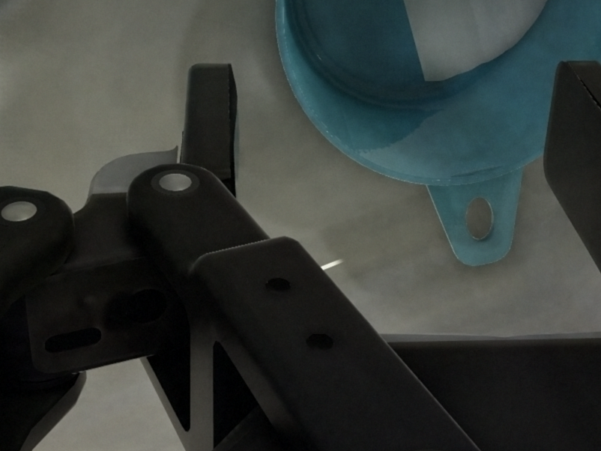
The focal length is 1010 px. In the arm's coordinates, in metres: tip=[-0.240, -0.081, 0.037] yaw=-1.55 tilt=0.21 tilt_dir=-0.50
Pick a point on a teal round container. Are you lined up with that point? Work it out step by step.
Teal round container: pixel (441, 141)
Where the gripper would land: (283, 7)
Offset right in the picture ≈ 0.048 m
Offset up in the picture ≈ -0.042 m
Picture right, in the arm's axes = (cos(yaw), sin(yaw)) = (cos(-1.55), sin(-1.55)) = (0.021, -1.000)
Picture up, in the arm's axes = (-sin(yaw), cos(yaw)) = (1.000, 0.021)
Move = offset right * picture right + offset up * picture up = 0.048 * (0.021, -1.000) + (-0.042) * (1.000, 0.021) = (-0.041, -0.049) m
Target = tip + move = (-0.240, -0.081) + (-0.041, -0.049) = (-0.281, -0.130) m
Distance to move = sqrt((-0.041)^2 + (-0.049)^2) = 0.064 m
Lined up (within 0.02 m)? 0.064 >= 0.02, so no
